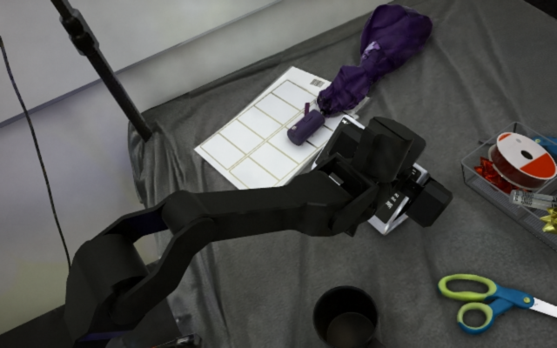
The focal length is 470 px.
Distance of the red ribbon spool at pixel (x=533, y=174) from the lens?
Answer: 697 mm.
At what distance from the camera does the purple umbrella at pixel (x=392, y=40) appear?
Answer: 976 mm.
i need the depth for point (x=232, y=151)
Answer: 963 mm.
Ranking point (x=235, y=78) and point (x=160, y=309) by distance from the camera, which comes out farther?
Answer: Point (x=235, y=78).
